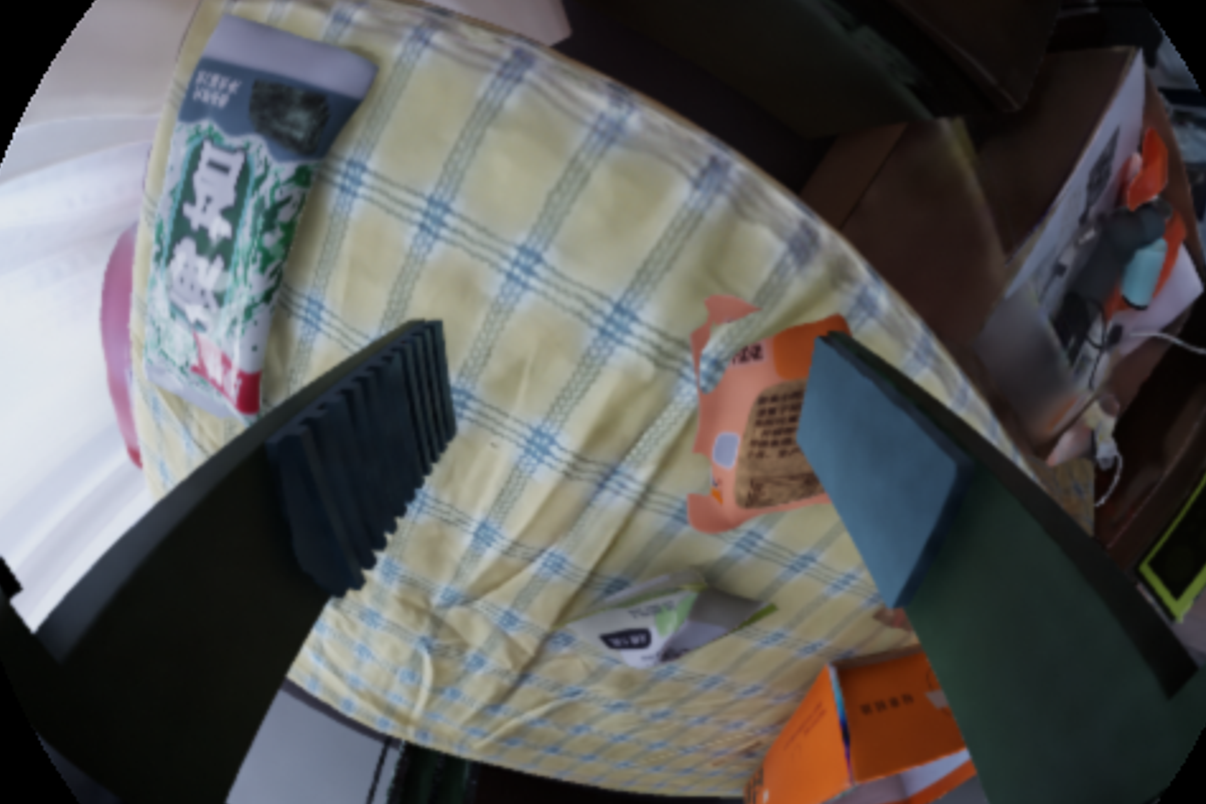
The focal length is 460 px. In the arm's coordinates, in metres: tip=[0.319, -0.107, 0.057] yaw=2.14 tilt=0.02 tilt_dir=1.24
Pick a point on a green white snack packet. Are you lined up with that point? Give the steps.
Green white snack packet: pixel (647, 629)
Going straight down, the gripper lands at: (625, 321)
Error right in the image ≈ 0.012 m
Error up in the image ≈ -0.112 m
Image right, in the arm's axes = (cos(yaw), sin(yaw)) = (cos(2.14), sin(2.14)) = (-0.539, 0.842)
Image up, in the arm's axes = (-sin(yaw), cos(yaw)) = (-0.842, -0.539)
Move = error right × image right + error up × image up = 0.012 × (-0.539, 0.842) + (-0.112) × (-0.842, -0.539) = (0.088, 0.070) m
New position = tip + move = (0.319, -0.107) + (0.088, 0.070) = (0.407, -0.037) m
Distance to move = √(0.088² + 0.070²) = 0.112 m
Lined up (within 0.02 m)? 0.112 ≥ 0.02, so no
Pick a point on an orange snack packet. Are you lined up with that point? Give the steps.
Orange snack packet: pixel (728, 433)
Going straight down, the gripper lands at: (625, 321)
Error right in the image ≈ 0.033 m
Error up in the image ≈ -0.033 m
Image right, in the arm's axes = (cos(yaw), sin(yaw)) = (cos(2.14), sin(2.14)) = (-0.539, 0.842)
Image up, in the arm's axes = (-sin(yaw), cos(yaw)) = (-0.842, -0.539)
Move = error right × image right + error up × image up = 0.033 × (-0.539, 0.842) + (-0.033) × (-0.842, -0.539) = (0.010, 0.046) m
New position = tip + move = (0.319, -0.107) + (0.010, 0.046) = (0.329, -0.061) m
Distance to move = √(0.010² + 0.046²) = 0.047 m
Lined up (within 0.02 m)? 0.047 ≥ 0.02, so no
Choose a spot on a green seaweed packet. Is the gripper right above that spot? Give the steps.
Green seaweed packet: pixel (230, 222)
Going straight down, the gripper lands at: (625, 321)
Error right in the image ≈ -0.124 m
Error up in the image ≈ 0.039 m
Image right, in the arm's axes = (cos(yaw), sin(yaw)) = (cos(2.14), sin(2.14)) = (-0.539, 0.842)
Image up, in the arm's axes = (-sin(yaw), cos(yaw)) = (-0.842, -0.539)
Move = error right × image right + error up × image up = -0.124 × (-0.539, 0.842) + 0.039 × (-0.842, -0.539) = (0.034, -0.125) m
New position = tip + move = (0.319, -0.107) + (0.034, -0.125) = (0.353, -0.232) m
Distance to move = √(0.034² + (-0.125)²) = 0.130 m
Lined up (within 0.02 m)? 0.130 ≥ 0.02, so no
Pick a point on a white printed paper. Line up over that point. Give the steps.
White printed paper: pixel (1074, 202)
Going straight down, the gripper lands at: (625, 321)
Error right in the image ≈ 0.365 m
Error up in the image ≈ 0.098 m
Image right, in the arm's axes = (cos(yaw), sin(yaw)) = (cos(2.14), sin(2.14)) = (-0.539, 0.842)
Image up, in the arm's axes = (-sin(yaw), cos(yaw)) = (-0.842, -0.539)
Move = error right × image right + error up × image up = 0.365 × (-0.539, 0.842) + 0.098 × (-0.842, -0.539) = (-0.279, 0.255) m
New position = tip + move = (0.319, -0.107) + (-0.279, 0.255) = (0.040, 0.148) m
Distance to move = √((-0.279)² + 0.255²) = 0.378 m
Lined up before moving (within 0.02 m)? 0.378 ≥ 0.02, so no
